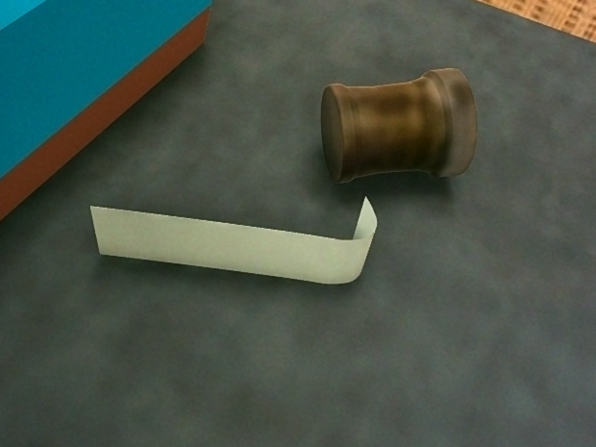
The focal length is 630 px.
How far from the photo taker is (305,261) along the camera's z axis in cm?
14.9

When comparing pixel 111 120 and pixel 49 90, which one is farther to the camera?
pixel 111 120

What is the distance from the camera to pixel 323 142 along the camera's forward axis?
6.98 inches

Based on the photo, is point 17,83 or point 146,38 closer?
point 17,83

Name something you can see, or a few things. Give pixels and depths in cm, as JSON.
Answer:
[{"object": "off-white strip", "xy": [184, 239], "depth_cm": 14.6}, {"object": "dark brown stopper", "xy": [438, 123], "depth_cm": 15.8}]

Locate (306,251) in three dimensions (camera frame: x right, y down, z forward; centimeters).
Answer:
(0.2, 0.6, 14.5)

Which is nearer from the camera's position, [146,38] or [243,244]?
[243,244]

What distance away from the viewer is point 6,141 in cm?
14.1

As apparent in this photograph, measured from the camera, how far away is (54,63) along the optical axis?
0.466ft

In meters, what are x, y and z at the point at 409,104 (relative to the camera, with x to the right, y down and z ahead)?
(0.028, -0.030, 0.159)

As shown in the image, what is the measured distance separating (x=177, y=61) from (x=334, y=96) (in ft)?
0.201

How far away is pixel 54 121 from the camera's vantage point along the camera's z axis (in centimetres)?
15.4

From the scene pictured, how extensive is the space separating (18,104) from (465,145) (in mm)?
106

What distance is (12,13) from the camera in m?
0.125

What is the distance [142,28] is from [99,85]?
0.063 ft

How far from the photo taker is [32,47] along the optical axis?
5.22 inches

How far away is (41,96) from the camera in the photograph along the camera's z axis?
0.144m

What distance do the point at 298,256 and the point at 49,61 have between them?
71 millimetres
